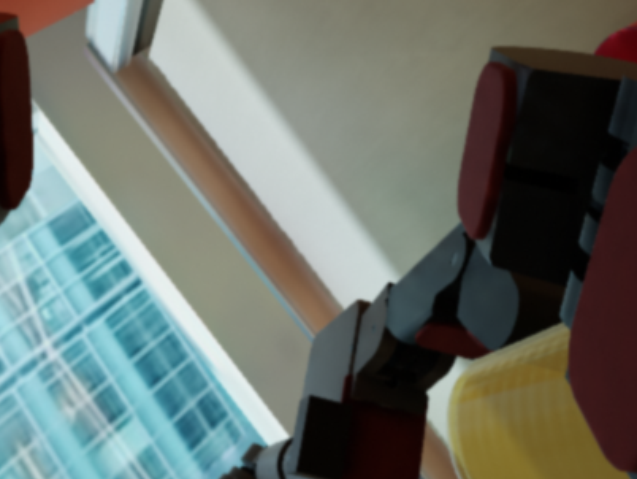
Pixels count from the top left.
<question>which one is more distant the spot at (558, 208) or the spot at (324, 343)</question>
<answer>The spot at (324, 343) is farther.</answer>
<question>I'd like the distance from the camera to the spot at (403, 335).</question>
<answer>Roughly 335 millimeters.</answer>
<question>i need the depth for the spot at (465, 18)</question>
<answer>Roughly 626 millimeters from the viewpoint.</answer>
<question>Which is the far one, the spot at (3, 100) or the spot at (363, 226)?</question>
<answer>It's the spot at (363, 226).</answer>
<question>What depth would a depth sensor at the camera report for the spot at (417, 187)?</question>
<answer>Its depth is about 817 millimeters.</answer>
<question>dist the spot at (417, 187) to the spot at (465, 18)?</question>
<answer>Approximately 232 millimeters.</answer>
